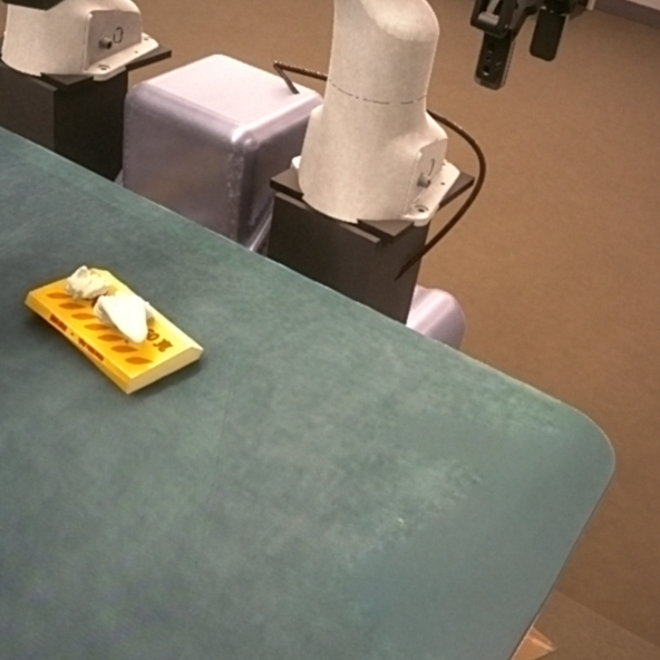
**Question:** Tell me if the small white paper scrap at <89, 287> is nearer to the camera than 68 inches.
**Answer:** Yes.

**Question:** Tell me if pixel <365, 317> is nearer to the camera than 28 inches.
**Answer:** No.

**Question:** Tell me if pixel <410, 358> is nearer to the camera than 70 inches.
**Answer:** Yes.

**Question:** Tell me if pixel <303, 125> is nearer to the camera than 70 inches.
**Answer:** Yes.

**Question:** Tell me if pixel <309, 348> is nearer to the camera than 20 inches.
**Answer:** No.

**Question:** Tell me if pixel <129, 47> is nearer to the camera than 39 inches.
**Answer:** No.

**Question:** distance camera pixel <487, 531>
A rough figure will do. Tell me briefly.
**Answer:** That's 30 inches.

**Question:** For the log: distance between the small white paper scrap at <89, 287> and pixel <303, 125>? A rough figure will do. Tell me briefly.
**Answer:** Just about 20 inches.

